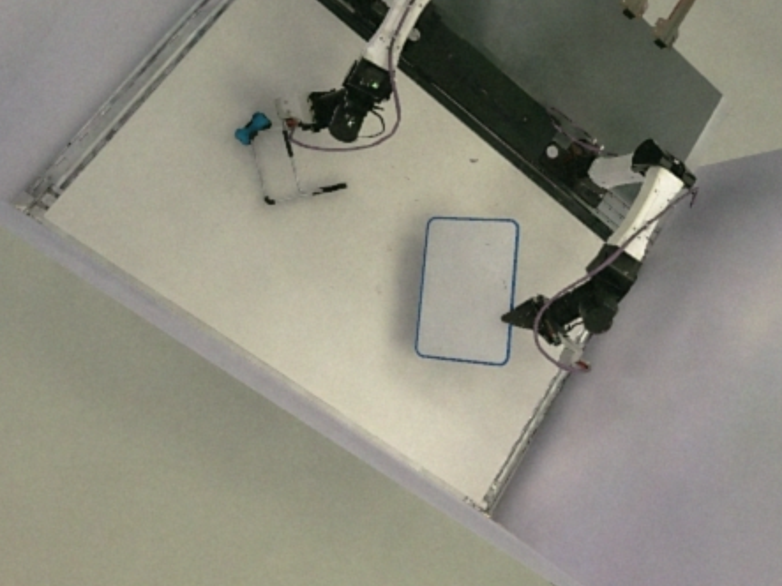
The photo places the whiteboard at x=451, y=330 at a depth of 1.55 meters.
Based on the photo, the length of the whiteboard at x=451, y=330 is estimated at 0.30 meters.
